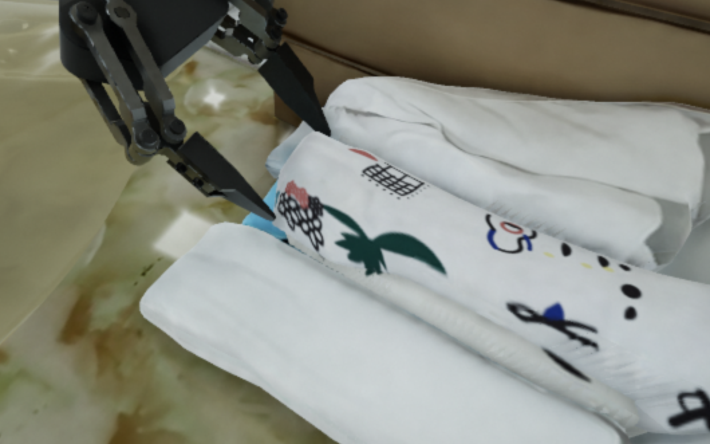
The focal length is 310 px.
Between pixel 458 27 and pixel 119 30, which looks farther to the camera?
pixel 458 27

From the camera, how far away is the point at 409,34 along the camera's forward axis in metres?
0.24

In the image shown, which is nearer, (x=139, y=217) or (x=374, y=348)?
(x=374, y=348)

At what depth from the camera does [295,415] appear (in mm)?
191

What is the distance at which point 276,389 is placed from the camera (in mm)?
157

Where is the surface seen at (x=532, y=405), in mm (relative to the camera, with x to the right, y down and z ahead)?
(76, 83, 155)

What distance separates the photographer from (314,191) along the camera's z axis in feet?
0.56

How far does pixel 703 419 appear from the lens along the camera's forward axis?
0.421 ft

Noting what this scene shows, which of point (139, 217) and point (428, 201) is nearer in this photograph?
point (428, 201)

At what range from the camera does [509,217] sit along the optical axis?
0.18 m

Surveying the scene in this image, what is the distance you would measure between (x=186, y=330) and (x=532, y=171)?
213 mm

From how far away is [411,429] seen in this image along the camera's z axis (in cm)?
14.5

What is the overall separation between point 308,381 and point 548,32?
0.778ft

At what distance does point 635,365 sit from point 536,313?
3.5 centimetres

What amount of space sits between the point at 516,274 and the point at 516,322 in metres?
0.02

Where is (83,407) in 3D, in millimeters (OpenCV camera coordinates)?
(-172, 116, 166)

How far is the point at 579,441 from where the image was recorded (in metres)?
0.15

